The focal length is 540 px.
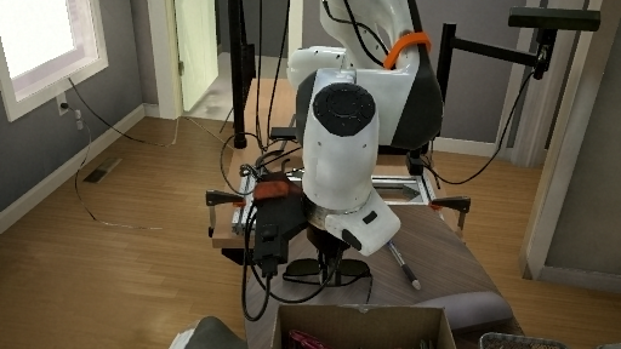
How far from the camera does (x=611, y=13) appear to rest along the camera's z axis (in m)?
1.80

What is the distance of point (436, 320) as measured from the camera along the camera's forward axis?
65.3 cm

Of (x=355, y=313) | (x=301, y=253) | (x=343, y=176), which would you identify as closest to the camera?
(x=343, y=176)

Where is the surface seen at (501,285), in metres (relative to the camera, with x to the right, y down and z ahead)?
(0.814, 0.473, 2.317)

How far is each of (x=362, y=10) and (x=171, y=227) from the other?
6.689 feet

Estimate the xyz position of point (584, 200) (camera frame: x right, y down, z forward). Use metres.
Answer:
(1.078, 0.103, 2.145)

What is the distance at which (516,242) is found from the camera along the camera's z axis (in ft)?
8.50

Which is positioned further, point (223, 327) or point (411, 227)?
point (223, 327)

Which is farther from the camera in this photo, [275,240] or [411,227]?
[411,227]

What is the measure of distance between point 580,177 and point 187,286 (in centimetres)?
162.1

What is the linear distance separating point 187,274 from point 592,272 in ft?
5.60

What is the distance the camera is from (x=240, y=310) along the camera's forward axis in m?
2.13

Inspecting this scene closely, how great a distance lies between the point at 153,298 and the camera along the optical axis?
217.4 cm

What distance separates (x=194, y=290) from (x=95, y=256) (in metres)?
0.52

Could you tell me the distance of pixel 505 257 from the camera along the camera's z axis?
2.49 metres

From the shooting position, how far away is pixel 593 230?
2.20 metres

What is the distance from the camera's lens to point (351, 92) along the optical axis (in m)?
0.59
